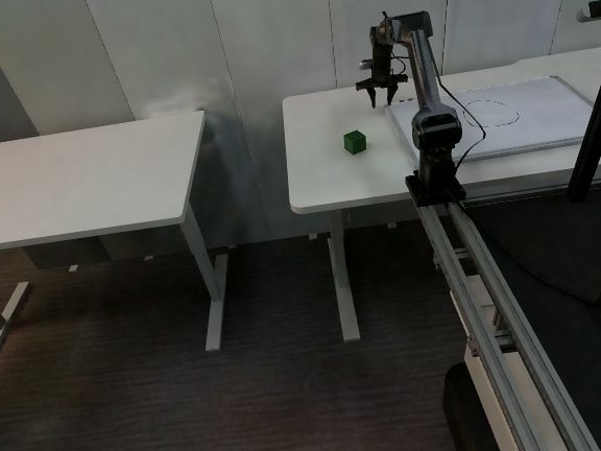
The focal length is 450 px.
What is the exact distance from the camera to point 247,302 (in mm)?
1976

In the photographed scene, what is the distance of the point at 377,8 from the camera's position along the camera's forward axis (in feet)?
5.13

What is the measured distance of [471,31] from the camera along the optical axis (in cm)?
164.1

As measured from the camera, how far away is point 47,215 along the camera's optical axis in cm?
135.3

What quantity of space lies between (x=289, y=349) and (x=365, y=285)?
1.451 ft

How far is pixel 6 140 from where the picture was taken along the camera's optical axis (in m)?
1.82

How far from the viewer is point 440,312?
1.80 m

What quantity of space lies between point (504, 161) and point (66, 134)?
1.59 m

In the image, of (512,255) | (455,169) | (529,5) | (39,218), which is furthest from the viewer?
(529,5)

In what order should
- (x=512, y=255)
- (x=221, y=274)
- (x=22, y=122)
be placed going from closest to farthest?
1. (x=512, y=255)
2. (x=22, y=122)
3. (x=221, y=274)

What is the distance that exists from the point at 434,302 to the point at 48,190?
1496 millimetres

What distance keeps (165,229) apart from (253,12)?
3.595 feet

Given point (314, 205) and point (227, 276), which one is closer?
point (314, 205)

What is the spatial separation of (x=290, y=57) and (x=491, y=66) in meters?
0.78

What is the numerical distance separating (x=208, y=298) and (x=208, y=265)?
0.837 feet

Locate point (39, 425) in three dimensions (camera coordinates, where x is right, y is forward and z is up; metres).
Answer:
(-0.979, 1.658, -0.748)

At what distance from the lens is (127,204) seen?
1.34m

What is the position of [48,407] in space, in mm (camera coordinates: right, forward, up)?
(-972, 1709, -703)

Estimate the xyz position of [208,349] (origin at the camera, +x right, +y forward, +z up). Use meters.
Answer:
(-0.371, 1.789, -0.496)

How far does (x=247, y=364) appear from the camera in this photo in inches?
68.45

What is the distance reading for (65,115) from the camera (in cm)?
175.8

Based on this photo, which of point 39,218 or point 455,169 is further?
point 39,218

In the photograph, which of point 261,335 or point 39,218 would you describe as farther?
point 261,335
